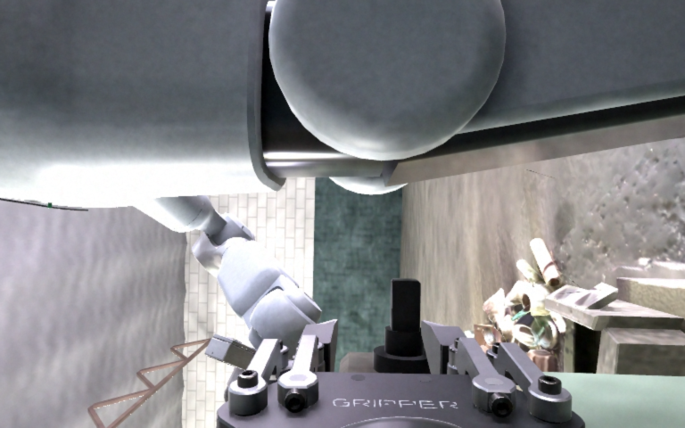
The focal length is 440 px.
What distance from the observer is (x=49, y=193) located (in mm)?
332

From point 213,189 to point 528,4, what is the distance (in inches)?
10.79

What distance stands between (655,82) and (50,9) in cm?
39.1

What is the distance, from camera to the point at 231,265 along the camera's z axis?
2.432ft

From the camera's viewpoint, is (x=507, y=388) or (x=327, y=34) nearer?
(x=507, y=388)

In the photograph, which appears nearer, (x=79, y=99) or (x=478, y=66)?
(x=478, y=66)

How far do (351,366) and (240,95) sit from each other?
193mm

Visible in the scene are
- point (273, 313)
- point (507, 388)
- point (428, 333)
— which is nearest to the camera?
point (507, 388)

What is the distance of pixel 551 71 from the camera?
10.89 inches

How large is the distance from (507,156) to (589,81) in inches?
4.01

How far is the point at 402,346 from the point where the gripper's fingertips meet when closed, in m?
0.039

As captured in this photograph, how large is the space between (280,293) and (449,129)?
39.8 centimetres

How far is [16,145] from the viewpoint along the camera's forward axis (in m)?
0.292

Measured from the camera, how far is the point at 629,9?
277 mm

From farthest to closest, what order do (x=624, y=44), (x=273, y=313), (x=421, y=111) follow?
(x=273, y=313), (x=624, y=44), (x=421, y=111)

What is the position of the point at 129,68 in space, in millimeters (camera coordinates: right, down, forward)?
(-144, -99, 297)

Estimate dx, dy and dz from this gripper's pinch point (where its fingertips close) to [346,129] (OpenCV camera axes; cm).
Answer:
(-1.7, -10.5, 2.2)

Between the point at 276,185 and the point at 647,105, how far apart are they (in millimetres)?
292

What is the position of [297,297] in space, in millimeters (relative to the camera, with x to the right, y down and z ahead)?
(-60, 112, 589)

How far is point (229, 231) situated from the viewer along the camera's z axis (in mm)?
875

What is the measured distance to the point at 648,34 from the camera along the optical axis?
0.906 ft

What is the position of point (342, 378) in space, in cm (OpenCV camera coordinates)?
(0.0, 5.0, 13.3)

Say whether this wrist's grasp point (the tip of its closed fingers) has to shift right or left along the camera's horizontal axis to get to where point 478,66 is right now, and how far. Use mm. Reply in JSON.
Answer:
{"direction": "right", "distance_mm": 57}

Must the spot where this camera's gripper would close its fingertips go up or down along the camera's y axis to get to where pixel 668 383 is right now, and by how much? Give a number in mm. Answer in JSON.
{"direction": "down", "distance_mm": 167}

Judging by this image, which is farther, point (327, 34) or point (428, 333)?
point (327, 34)

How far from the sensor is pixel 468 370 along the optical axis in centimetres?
13.5

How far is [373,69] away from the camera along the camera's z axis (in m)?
0.247
